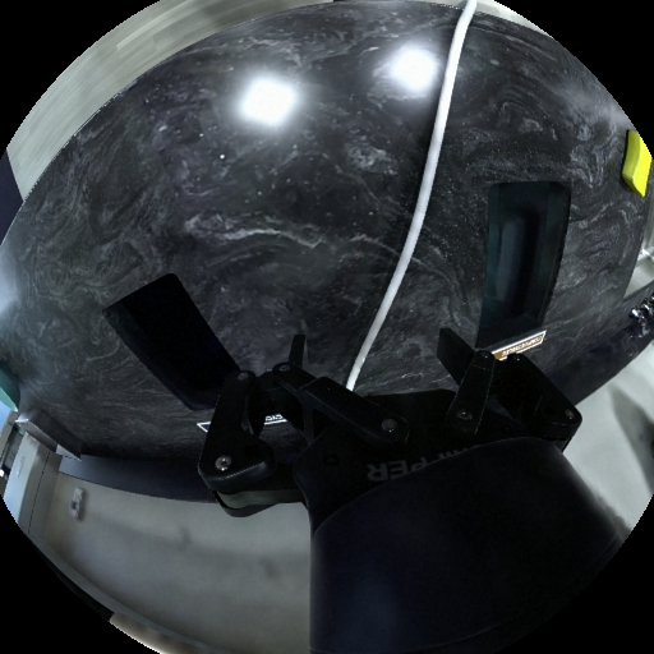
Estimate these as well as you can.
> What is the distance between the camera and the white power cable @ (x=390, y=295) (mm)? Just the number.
211
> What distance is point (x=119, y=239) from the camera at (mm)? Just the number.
171
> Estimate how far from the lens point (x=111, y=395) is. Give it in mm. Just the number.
316
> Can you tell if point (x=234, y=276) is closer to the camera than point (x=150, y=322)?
Yep
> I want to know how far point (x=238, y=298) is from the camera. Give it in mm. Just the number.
230
